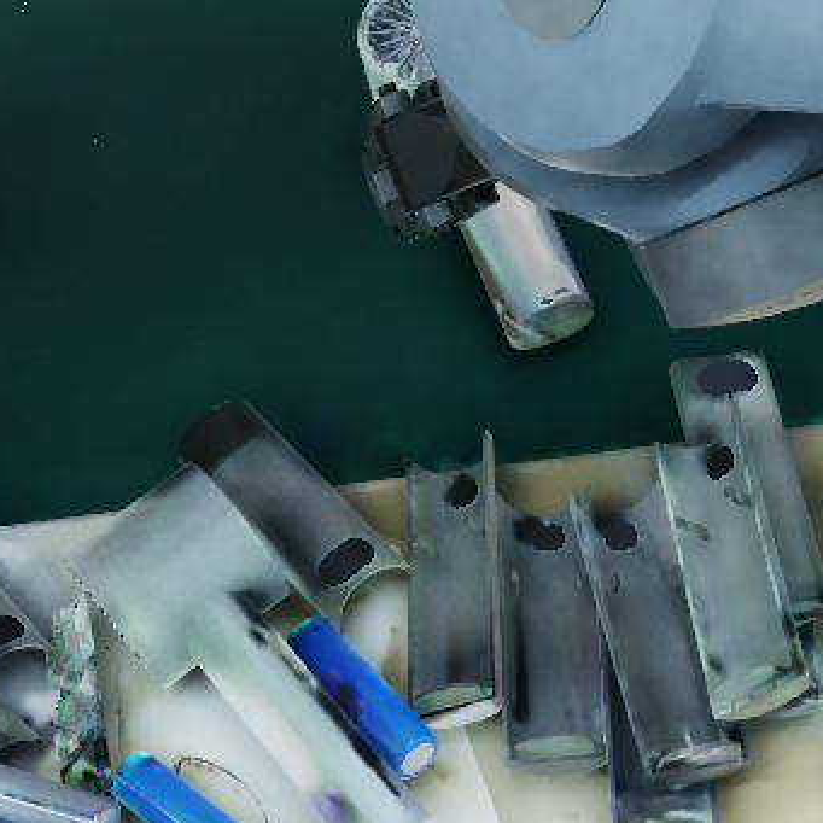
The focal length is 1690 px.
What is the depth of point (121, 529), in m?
0.541
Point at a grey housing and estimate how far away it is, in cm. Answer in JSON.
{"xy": [541, 696], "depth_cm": 55.1}
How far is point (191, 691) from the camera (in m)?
0.572
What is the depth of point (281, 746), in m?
0.519
